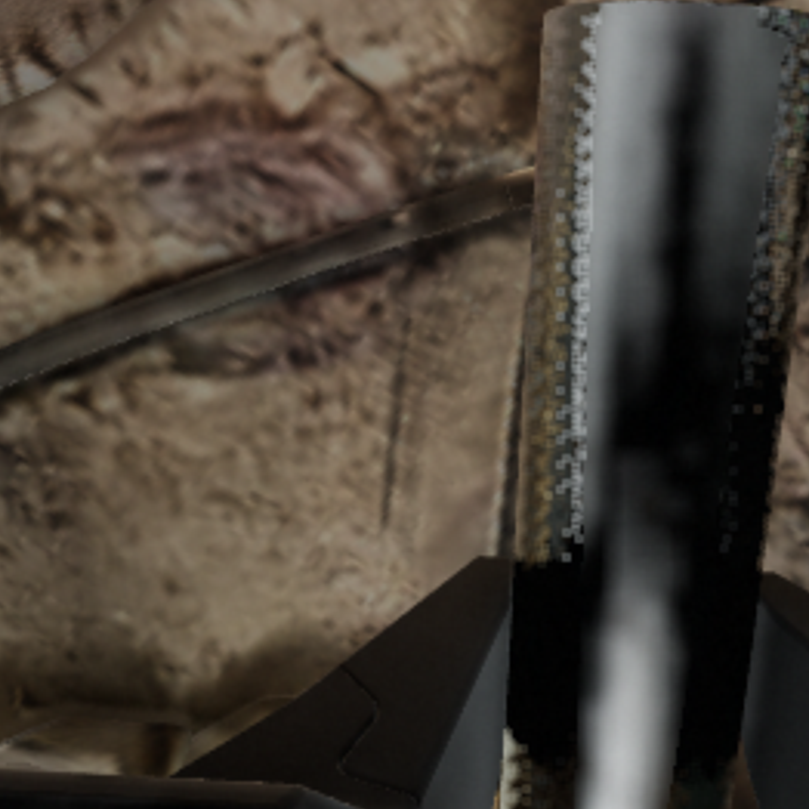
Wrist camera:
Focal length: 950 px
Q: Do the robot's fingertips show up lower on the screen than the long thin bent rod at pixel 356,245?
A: Yes
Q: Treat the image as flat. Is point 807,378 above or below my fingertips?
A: Above
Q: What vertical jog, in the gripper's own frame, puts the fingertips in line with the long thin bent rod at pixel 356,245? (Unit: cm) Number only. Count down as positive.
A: -2.3
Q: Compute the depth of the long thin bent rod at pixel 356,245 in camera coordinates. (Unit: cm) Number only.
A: 21.9
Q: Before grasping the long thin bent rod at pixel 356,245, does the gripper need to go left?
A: Yes
